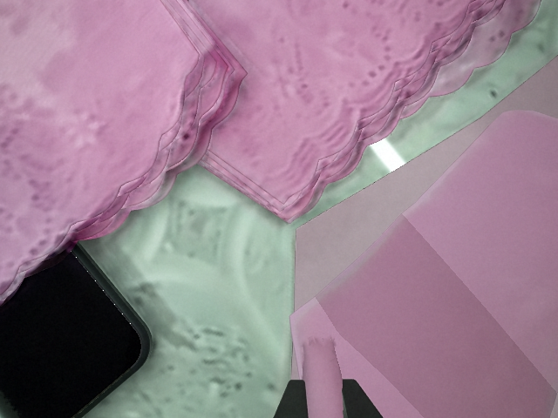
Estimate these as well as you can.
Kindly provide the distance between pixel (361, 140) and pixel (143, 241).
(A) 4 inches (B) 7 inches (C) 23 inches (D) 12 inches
(A) 4 inches
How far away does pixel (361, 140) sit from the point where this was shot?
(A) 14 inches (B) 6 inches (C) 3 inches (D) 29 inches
(B) 6 inches
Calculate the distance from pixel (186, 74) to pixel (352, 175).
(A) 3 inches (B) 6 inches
(A) 3 inches
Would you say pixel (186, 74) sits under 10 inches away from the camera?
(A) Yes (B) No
(A) Yes
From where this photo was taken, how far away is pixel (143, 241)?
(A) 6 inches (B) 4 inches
(A) 6 inches
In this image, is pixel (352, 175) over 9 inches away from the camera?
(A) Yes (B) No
(B) No
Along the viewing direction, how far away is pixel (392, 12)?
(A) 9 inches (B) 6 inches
(B) 6 inches
